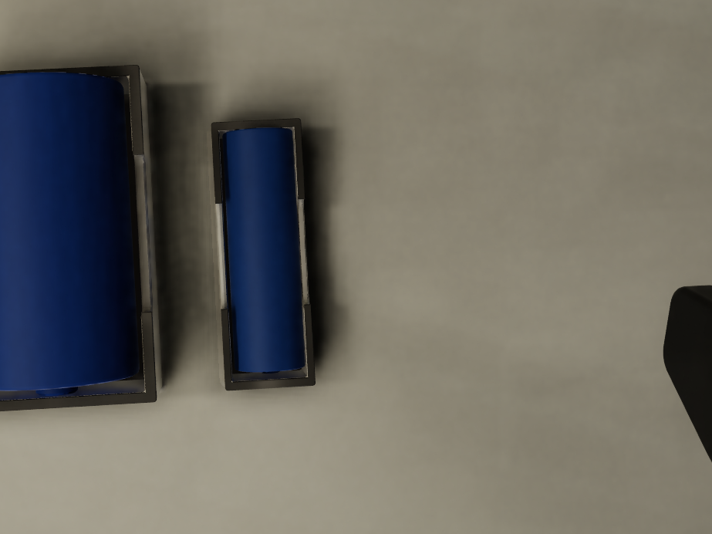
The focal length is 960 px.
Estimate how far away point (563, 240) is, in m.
0.209
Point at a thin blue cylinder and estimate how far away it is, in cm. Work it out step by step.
Location: (271, 230)
Opposite edges: (257, 127), (270, 373)
Span in pixels = √((270 − 257)² + (373 − 127)²) = 246 px
Actual span ≈ 4.9 cm
Distance from the camera = focal length × actual span / span in pixels = 960 × 4.9 / 246 = 19.1 cm
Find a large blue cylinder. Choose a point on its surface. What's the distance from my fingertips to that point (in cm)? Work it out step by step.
Where the fingertips would meet: at (300, 350), depth ≈ 11.3 cm
Large blue cylinder: at (42, 172), depth ≈ 17.3 cm
Forward = object depth − fingertip depth = 17.3 − 11.3 = 6.0 cm
Right of the fingertips ≈ -4.3 cm
Down from the fingertips ≈ -2.5 cm
Straight-line distance = √(forward² + right² + down²) = √(6.0² + (-4.3)² + (-2.5)²) = 7.8 cm
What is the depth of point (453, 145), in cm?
20.9
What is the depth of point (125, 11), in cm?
20.7
